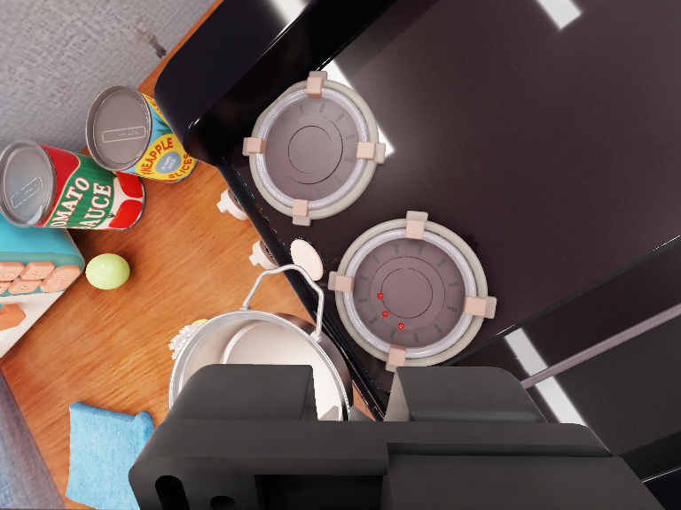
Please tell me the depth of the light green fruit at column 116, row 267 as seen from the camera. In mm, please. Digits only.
291

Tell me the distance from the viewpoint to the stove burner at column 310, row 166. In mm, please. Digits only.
197

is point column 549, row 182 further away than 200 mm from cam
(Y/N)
N.

